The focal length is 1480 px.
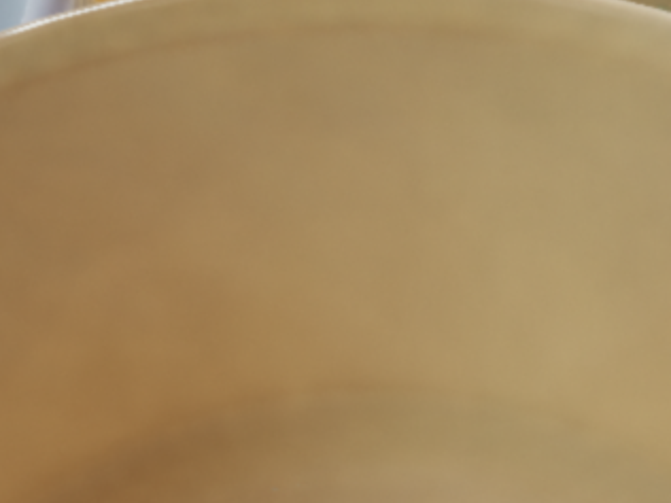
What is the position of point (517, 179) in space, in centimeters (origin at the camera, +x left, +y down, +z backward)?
(-4.3, -1.7, -35.2)

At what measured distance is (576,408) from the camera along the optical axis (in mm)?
389

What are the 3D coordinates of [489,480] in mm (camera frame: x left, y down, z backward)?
(-42, 62, -400)

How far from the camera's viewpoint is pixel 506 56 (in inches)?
13.03

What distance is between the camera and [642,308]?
0.360 metres

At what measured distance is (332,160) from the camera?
358 millimetres

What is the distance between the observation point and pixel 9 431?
1.254 feet

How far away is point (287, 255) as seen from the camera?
1.238 feet

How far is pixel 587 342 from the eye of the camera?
37.5 centimetres

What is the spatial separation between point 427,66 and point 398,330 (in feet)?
0.271

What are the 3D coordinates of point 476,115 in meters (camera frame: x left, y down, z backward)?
(-0.033, -0.031, -0.344)

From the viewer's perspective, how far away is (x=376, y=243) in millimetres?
374

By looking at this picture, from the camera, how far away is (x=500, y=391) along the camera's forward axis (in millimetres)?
396
